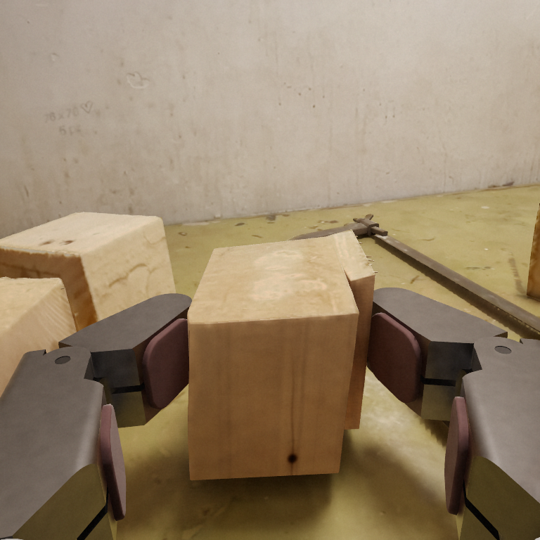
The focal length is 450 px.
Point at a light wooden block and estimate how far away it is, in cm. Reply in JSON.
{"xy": [304, 332], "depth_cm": 15.6}
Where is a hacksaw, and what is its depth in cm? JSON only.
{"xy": [363, 226], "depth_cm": 48.4}
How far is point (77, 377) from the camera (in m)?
0.139
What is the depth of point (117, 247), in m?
0.284
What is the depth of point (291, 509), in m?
0.191
